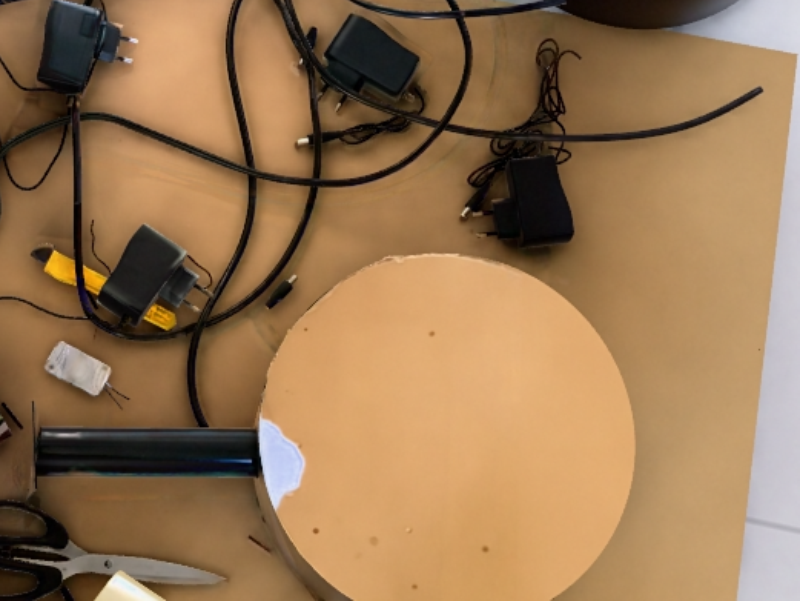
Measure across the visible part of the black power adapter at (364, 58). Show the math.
True size ≈ 7.6 cm
Edge pixels: (333, 37), (406, 86)
Size in pixels = sqrt((406 - 333)^2 + (86 - 37)^2) = 88 px
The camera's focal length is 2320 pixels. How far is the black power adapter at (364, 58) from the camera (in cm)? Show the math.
Depth = focal length * true size / size in pixels = 2320 * 7.6 / 88 = 200.4 cm
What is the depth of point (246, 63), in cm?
202.0
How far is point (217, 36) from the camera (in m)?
2.025
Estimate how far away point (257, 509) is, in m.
1.907
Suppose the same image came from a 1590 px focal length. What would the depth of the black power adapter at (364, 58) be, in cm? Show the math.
Depth = focal length * true size / size in pixels = 1590 * 7.6 / 88 = 137.3 cm
